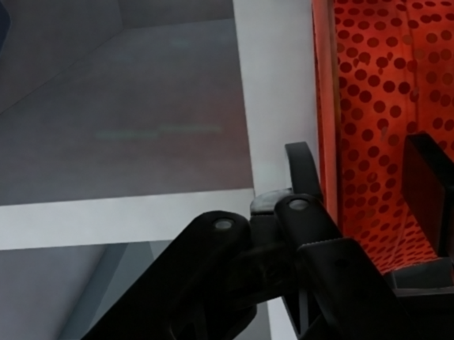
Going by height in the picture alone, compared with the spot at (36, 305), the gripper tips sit higher.
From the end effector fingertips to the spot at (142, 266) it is 42 centimetres.
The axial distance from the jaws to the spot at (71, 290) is 19 centimetres.
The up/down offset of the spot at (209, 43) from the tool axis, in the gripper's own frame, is 4 centimetres down.
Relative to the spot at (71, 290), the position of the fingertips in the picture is higher.
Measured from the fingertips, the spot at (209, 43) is 35 centimetres away.
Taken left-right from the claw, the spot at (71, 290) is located 18 centimetres left.
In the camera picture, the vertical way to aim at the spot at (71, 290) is down.
